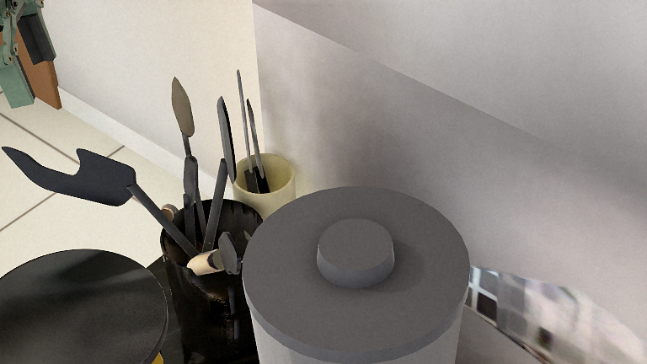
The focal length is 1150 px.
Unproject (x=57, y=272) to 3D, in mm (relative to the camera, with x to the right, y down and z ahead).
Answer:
(-235, 80, 1013)

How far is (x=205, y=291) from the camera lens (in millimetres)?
1118

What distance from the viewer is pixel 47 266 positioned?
1.02 m

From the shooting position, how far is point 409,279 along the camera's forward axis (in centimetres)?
86.7

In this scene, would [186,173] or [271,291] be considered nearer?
[271,291]

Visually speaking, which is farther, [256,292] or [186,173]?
[186,173]

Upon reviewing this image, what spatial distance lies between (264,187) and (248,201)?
0.05 m

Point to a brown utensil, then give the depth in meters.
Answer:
[180, 93], 1.101 meters

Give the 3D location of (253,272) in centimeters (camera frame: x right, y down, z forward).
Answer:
(-5.4, 7.0, 88.1)

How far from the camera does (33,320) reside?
0.97 meters

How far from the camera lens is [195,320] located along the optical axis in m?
1.16

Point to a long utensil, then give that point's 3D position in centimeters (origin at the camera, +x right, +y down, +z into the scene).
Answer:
(249, 179), at (-7.8, -0.3, 120.7)

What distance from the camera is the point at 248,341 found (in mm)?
1201

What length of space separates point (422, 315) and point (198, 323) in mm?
378

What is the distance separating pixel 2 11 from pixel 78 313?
0.28 m

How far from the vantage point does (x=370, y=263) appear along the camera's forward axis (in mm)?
856

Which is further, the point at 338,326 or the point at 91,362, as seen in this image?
the point at 91,362

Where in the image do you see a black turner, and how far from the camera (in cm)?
(109, 186), 110.1 cm

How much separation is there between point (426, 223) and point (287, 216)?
0.366 ft

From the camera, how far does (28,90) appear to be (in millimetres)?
1054
